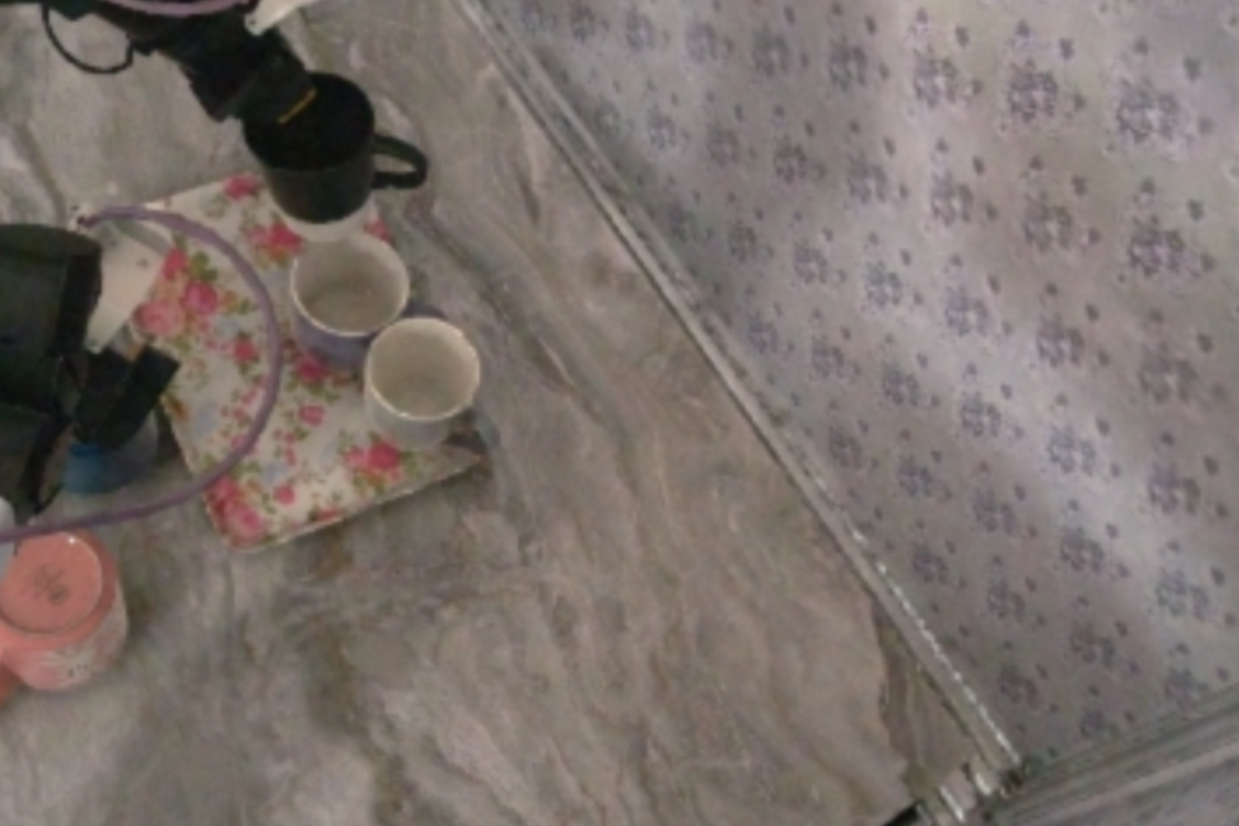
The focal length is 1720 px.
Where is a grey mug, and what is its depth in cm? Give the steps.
Position in the image: (432, 383)
Endpoints: (432, 318), (432, 448)
Size in pixels = 448 − 318 = 130 px
Actual size ≈ 9.6 cm
Distance from the camera = focal length × actual size ÷ size in pixels = 1720 × 9.6 ÷ 130 = 127.0 cm
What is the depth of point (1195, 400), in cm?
101.0
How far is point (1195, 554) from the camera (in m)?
1.079
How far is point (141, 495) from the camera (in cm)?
125.9
